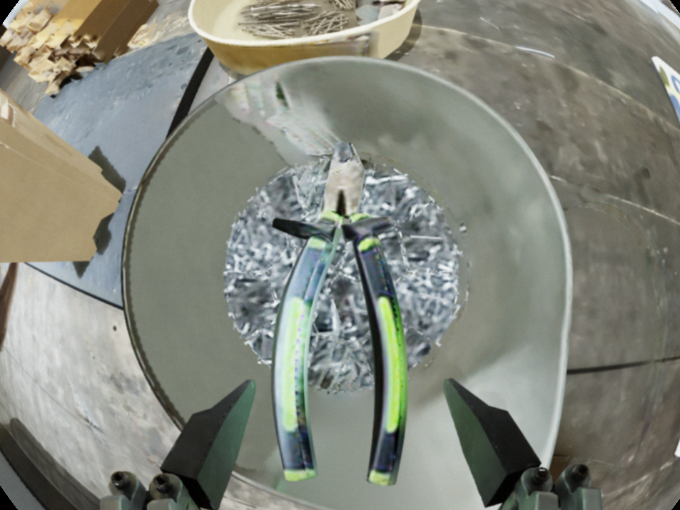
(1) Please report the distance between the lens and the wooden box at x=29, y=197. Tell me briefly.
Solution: Close to 0.123m.
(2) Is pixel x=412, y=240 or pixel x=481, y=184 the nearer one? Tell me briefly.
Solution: It looks like pixel x=481, y=184 is nearer.
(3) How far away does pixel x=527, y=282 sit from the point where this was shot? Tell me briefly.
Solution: 0.124m, roughly.
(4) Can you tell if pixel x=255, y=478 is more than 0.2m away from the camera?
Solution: nope
